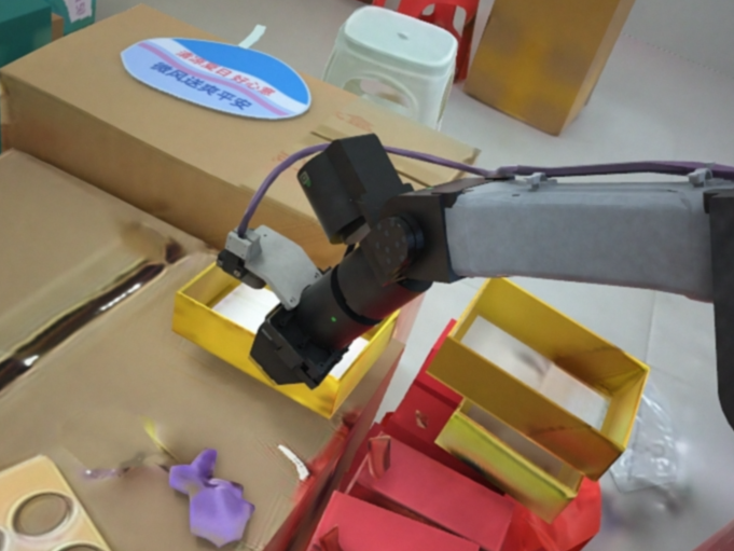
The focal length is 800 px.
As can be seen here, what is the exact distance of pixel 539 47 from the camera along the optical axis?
6.766ft

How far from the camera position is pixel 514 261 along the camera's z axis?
0.475 metres

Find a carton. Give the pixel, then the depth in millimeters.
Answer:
(550, 60), 2063 millimeters

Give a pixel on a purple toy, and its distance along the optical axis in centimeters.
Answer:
[224,519], 64.2 centimeters

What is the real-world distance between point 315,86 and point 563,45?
3.733ft

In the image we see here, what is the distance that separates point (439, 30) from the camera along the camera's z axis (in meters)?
1.742

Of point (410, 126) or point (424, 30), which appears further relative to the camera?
point (424, 30)

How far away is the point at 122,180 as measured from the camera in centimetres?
94.4

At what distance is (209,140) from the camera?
3.047 feet

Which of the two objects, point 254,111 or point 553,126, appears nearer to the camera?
point 254,111

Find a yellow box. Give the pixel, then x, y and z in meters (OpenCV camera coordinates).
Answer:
[548, 349], at (0.178, 0.073, 0.784)

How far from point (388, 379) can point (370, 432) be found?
109mm

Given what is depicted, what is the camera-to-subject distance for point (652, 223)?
0.399m

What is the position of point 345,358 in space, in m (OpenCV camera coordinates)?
(-0.021, 0.080, 0.773)

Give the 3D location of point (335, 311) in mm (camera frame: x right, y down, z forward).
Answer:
(-24, 27, 609)

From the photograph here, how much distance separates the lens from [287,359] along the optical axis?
2.052ft

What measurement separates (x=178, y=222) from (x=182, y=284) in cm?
10.7

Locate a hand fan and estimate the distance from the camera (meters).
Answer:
(244, 79), 1.049 meters

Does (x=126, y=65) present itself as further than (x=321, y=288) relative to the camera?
Yes

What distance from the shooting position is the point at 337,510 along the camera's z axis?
650mm

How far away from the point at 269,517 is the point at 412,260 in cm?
28.5
